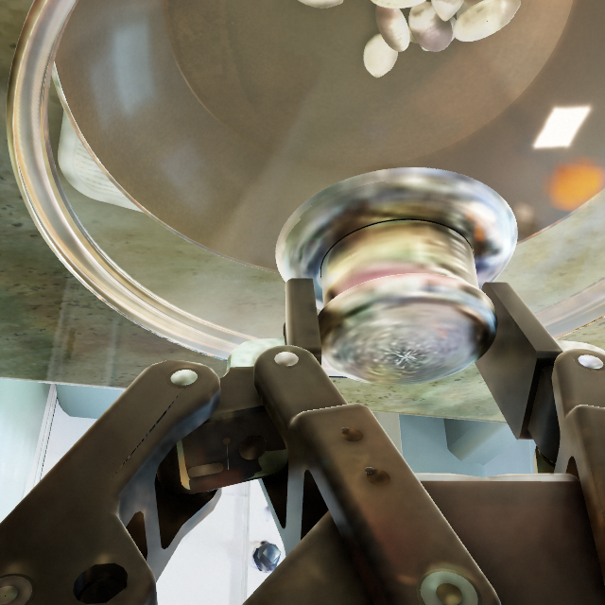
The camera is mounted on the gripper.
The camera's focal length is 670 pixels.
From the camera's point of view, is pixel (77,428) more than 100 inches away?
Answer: No.
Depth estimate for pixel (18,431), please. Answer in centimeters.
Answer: 136.1 centimeters.
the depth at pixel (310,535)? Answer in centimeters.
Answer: 8.9 centimeters.
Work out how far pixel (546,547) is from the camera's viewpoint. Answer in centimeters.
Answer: 8.5 centimeters.
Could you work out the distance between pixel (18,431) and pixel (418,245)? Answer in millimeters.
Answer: 1384 millimeters.
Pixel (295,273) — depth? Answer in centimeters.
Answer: 16.9 centimeters.
